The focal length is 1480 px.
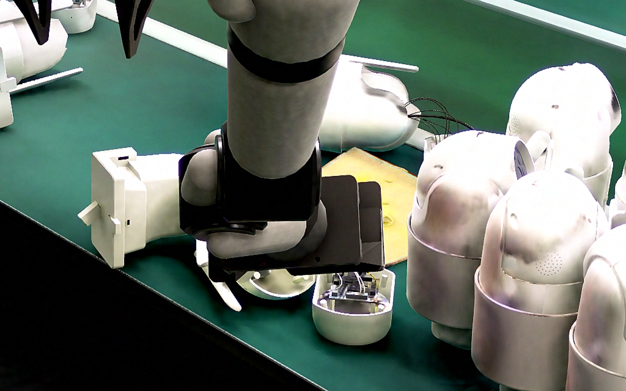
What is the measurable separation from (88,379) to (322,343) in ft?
4.499

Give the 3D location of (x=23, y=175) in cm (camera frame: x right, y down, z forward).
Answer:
(-29.3, -2.1, 149.1)

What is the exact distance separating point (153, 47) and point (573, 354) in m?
0.937

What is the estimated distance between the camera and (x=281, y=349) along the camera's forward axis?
3.995 feet

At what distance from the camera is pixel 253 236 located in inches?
38.26

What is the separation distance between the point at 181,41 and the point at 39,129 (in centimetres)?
31.0

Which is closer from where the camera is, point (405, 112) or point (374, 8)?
point (405, 112)

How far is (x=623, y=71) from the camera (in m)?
1.851

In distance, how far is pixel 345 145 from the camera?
1537mm

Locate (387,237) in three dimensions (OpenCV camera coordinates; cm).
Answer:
(7.1, 4.0, 139.4)

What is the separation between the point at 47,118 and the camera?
1.620 m

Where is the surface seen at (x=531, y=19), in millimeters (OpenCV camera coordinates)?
(296, -239, 1998)

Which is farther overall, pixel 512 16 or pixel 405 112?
pixel 512 16

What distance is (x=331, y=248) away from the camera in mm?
1058

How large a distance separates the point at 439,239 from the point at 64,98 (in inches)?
26.18

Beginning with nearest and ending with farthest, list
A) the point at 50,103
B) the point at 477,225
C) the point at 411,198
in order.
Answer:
the point at 477,225 < the point at 411,198 < the point at 50,103

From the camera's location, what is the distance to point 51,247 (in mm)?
2943

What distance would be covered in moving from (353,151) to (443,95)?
10.67 inches

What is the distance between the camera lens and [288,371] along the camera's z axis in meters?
1.208

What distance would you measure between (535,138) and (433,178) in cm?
11.4

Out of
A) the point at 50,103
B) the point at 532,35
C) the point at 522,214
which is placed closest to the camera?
the point at 522,214

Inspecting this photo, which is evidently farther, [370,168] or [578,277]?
[370,168]

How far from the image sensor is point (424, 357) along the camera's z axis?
121.6cm
